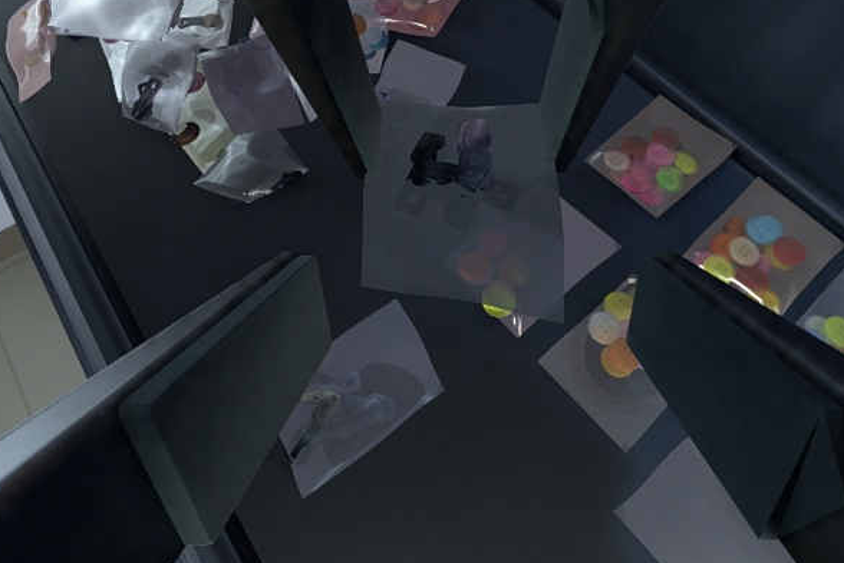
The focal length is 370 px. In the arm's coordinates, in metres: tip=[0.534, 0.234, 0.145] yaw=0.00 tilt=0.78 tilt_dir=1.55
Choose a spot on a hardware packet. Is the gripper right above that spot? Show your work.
Hardware packet: at (425, 210)
Going straight down, the gripper lands at: (470, 362)
Gap right in the picture ≈ -0.013 m
Gap up in the picture ≈ 0.027 m
Picture right, in the arm's axes = (cos(yaw), sin(yaw)) = (cos(0.00), sin(0.00)) = (1.000, 0.000)
Picture up, in the arm's axes = (-sin(yaw), cos(yaw)) = (0.000, 1.000)
Move = gap right * picture right + gap up * picture up = -0.013 * (1.000, 0.000) + 0.027 * (0.000, 1.000) = (-0.013, 0.027) m
New position = tip + move = (0.534, 0.234) + (-0.013, 0.027) = (0.521, 0.261) m
Distance to move = sqrt((-0.013)^2 + 0.027^2) = 0.030 m
Lined up (within 0.02 m)? 0.030 >= 0.02, so no
